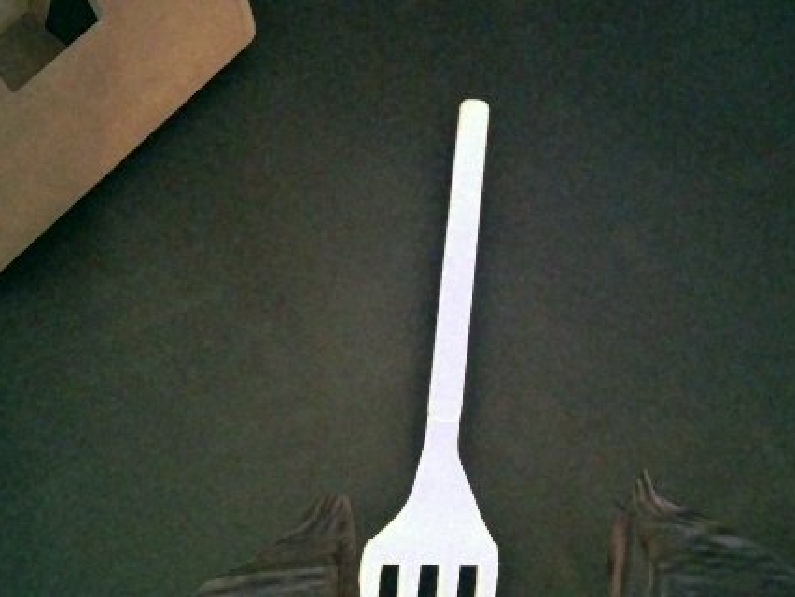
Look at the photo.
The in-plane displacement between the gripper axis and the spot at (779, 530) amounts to 5.5 cm to the right and 5.0 cm down.
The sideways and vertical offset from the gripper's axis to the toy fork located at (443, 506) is 0.3 cm to the left and 4.4 cm down.
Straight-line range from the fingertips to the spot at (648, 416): 8.3 cm.
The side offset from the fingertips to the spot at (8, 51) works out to 8.8 cm to the left.
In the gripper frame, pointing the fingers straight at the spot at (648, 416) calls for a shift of 3.4 cm to the right and 3.7 cm down.
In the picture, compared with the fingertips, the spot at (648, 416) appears higher.
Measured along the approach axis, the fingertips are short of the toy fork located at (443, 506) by 5.2 cm.
